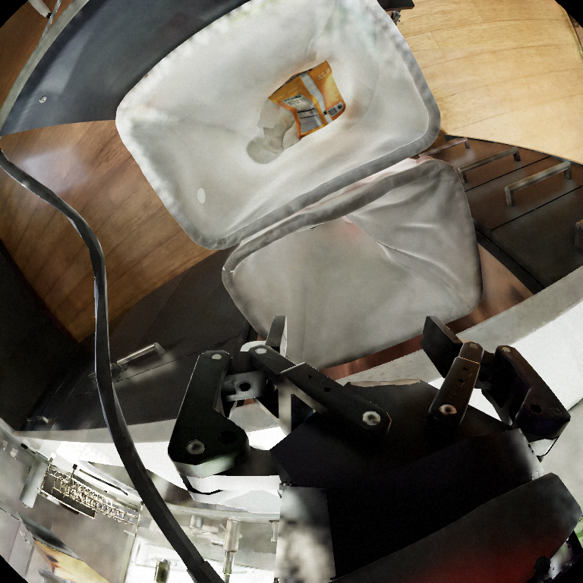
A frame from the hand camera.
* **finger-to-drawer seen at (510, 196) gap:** 14.4 in
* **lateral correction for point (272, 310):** left
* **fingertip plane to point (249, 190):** 15.9 in
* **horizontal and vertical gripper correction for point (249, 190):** 5.7 in left; 3.7 in up
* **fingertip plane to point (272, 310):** 11.5 in
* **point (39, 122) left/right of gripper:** left
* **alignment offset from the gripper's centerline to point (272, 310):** 3.5 in left; 4.7 in down
